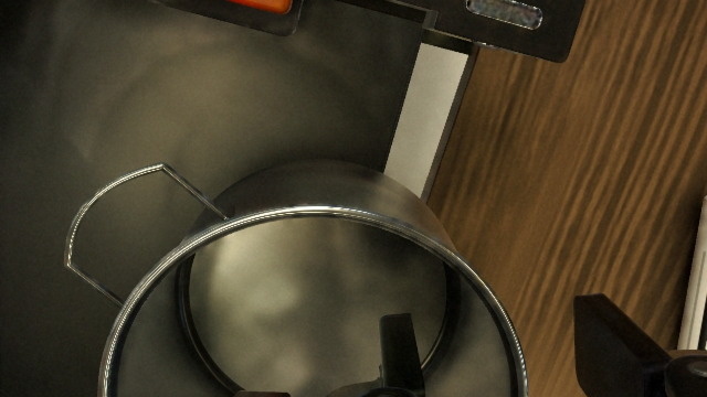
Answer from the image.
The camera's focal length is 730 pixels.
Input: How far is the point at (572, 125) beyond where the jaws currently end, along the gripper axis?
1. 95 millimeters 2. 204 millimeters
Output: 1
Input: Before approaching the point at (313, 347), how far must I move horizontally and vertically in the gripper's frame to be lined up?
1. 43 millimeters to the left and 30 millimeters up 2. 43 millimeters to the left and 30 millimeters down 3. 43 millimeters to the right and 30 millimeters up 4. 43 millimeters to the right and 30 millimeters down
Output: 2
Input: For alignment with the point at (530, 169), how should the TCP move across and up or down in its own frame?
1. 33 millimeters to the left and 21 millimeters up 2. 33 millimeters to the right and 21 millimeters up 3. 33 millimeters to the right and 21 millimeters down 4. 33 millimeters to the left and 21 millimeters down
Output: 2
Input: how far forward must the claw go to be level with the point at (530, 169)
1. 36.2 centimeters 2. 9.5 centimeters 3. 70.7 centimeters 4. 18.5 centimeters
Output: 2
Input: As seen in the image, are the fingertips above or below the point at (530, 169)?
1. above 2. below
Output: 2
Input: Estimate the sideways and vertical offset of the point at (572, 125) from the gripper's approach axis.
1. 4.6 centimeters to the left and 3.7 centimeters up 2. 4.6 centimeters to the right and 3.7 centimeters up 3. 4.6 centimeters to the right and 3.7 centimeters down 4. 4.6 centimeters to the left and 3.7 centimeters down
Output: 2
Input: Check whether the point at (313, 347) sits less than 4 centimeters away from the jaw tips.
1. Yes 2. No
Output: 2
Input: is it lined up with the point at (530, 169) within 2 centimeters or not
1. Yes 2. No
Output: 2
